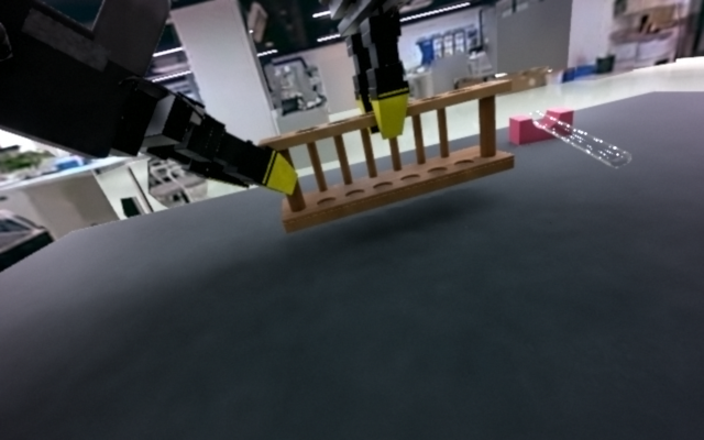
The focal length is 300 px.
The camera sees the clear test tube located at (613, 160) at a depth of 13 inches.
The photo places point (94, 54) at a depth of 6 inches.
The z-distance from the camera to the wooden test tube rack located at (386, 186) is 12 inches.
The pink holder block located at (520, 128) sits 18 inches from the camera.
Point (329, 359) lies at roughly 7 inches from the camera.
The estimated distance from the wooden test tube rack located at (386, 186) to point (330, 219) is 3 inches.
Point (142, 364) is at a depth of 8 inches.
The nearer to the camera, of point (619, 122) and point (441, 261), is point (441, 261).
